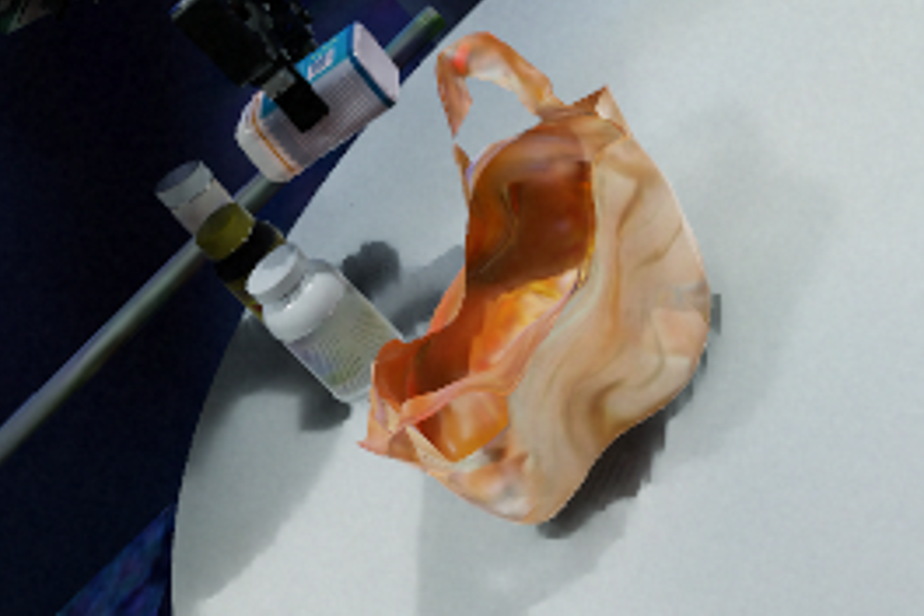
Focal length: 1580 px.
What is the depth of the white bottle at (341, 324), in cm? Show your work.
True span ≈ 5.5 cm
Edges: (303, 363), (367, 299)
Apparent span = √((367 − 303)² + (363 − 299)²) = 91 px
Distance from the camera = focal length × true span / apparent span = 1580 × 5.5 / 91 = 95.5 cm
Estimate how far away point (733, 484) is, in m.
0.703
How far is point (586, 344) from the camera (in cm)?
73.8
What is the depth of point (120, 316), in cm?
180.5
